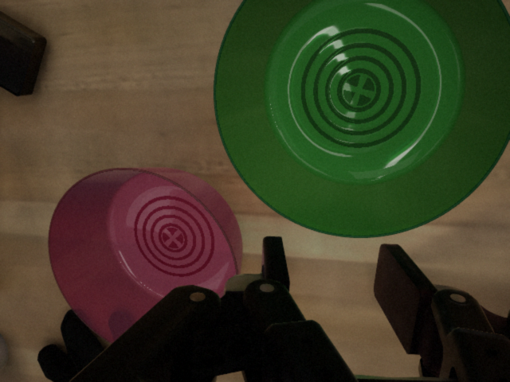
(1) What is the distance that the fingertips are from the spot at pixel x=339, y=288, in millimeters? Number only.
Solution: 117
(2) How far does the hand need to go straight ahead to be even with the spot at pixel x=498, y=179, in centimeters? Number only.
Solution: 7
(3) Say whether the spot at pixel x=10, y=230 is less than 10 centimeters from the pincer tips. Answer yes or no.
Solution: No
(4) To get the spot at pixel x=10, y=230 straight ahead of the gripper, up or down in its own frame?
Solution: down
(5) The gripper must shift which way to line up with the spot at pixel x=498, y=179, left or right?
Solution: right
